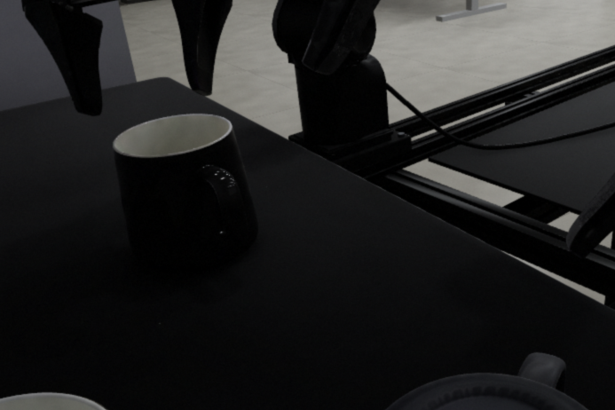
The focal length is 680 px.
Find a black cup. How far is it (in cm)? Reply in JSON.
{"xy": [199, 164], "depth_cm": 45.3}
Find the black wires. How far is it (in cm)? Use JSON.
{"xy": [571, 135], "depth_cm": 83.8}
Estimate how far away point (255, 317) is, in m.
0.432
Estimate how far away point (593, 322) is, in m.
0.409
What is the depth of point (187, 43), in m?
0.429
